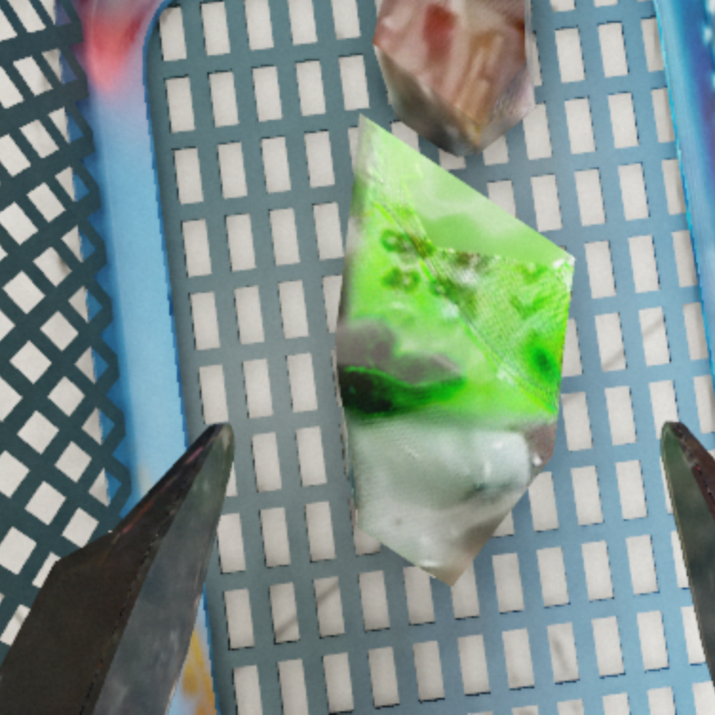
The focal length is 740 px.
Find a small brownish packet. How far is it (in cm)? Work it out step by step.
Pixel: (442, 71)
Endpoints: (382, 73), (532, 65)
Span in the image = √((532 - 382)² + (73 - 65)²) = 150 px
Real span ≈ 5.2 cm
Distance = focal length × real span / span in the image = 740 × 5.2 / 150 = 25.7 cm
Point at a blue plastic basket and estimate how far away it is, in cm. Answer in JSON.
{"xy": [134, 202], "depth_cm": 26.8}
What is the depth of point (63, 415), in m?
0.231
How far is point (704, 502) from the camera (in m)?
0.105
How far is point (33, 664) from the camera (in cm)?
8.3
